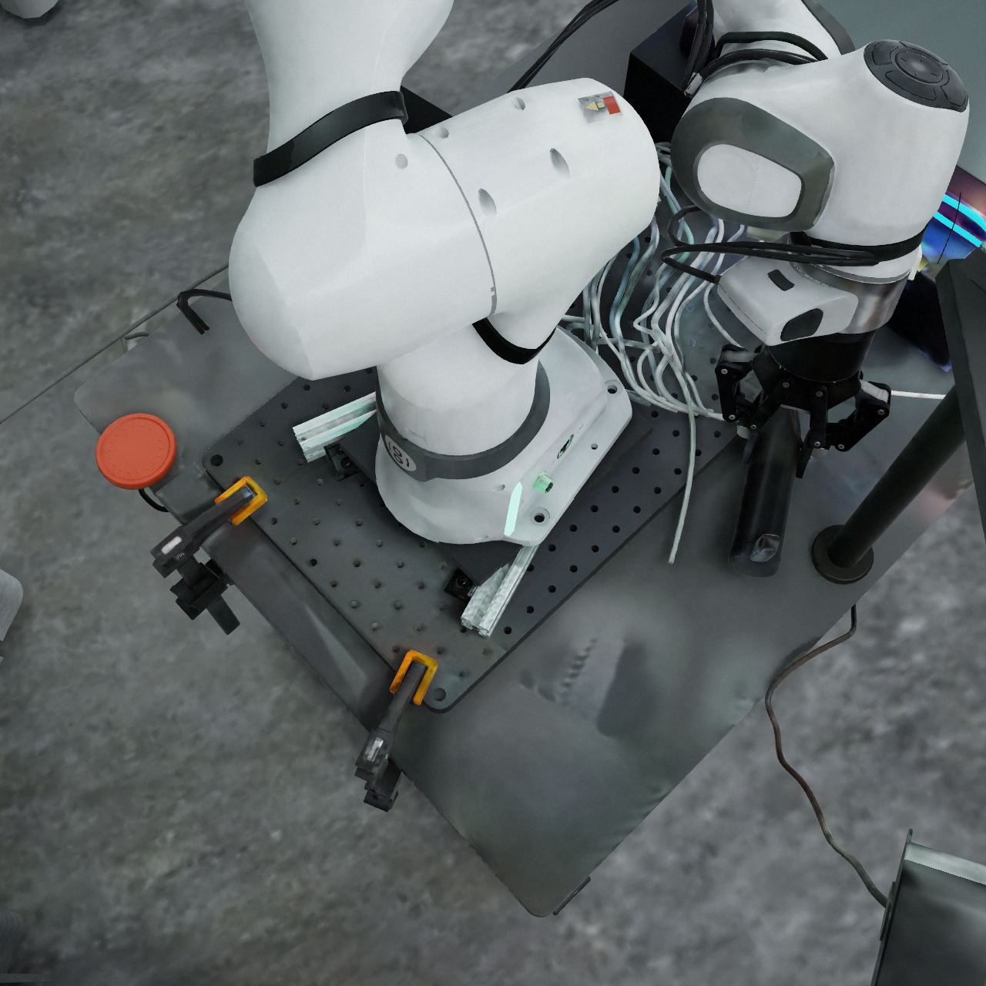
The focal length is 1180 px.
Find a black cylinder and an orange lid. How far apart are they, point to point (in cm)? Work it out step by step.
Black cylinder: at (752, 560), depth ≈ 93.4 cm
Orange lid: at (140, 461), depth ≈ 101.9 cm
Gap across the image ≈ 51.4 cm
Depth gap = 101.9 − 93.4 = 8.5 cm
Straight-line distance = √(gap across the image² + depth gap²) = √(51.4² + 8.5²) = 52.1 cm
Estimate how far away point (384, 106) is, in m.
0.595
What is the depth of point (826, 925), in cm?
168.8
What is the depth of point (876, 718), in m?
1.806
